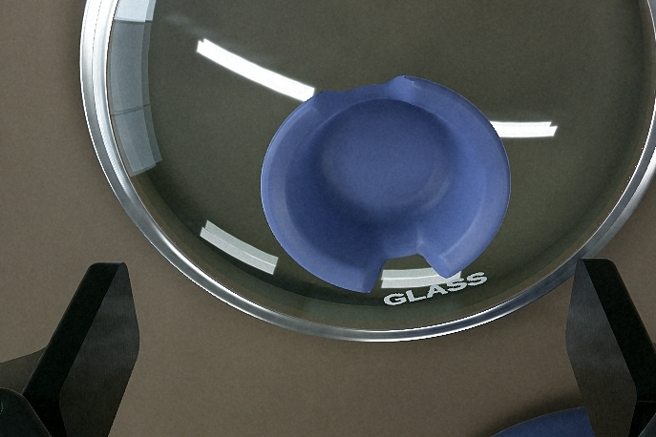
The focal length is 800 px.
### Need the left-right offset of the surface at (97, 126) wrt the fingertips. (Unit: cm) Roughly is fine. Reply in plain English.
Centering the tool tip on the surface at (97, 126) calls for a sideways translation of 8 cm left.

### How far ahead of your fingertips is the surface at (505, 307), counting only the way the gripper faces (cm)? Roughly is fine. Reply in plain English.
Along the tool axis, the surface at (505, 307) sits beyond the tool tip by 8 cm.

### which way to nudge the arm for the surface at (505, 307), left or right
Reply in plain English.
To center on the surface at (505, 307), the arm must translate right.

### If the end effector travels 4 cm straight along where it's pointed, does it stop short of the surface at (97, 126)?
Yes

